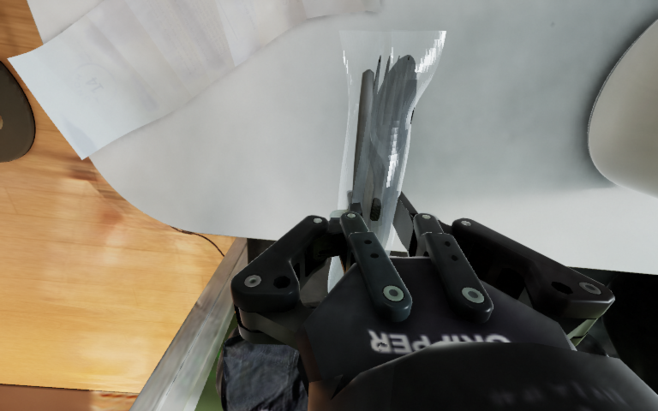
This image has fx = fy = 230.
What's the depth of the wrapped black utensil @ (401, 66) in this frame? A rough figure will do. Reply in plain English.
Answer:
12 cm or so.
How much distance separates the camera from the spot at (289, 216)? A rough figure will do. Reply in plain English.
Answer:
It's roughly 25 cm from the lens.
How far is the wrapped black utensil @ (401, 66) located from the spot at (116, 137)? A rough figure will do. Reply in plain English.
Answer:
Roughly 23 cm in a straight line.
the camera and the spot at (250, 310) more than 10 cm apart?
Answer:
no
